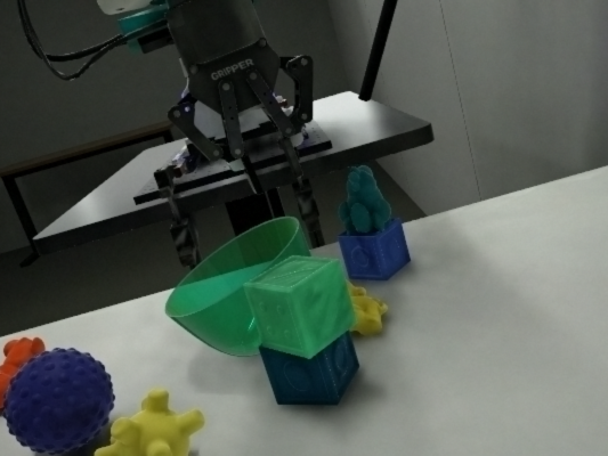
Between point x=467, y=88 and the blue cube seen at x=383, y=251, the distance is 135 cm.
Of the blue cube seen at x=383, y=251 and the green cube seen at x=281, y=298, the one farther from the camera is the blue cube.
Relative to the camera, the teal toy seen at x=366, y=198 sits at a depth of 66 cm.
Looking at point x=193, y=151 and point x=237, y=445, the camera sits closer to point x=237, y=445.
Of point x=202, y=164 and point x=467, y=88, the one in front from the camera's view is point x=202, y=164.
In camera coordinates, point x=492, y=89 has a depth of 164 cm.
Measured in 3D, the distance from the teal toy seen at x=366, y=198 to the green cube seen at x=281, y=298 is 26 cm.
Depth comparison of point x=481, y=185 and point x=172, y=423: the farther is point x=481, y=185.
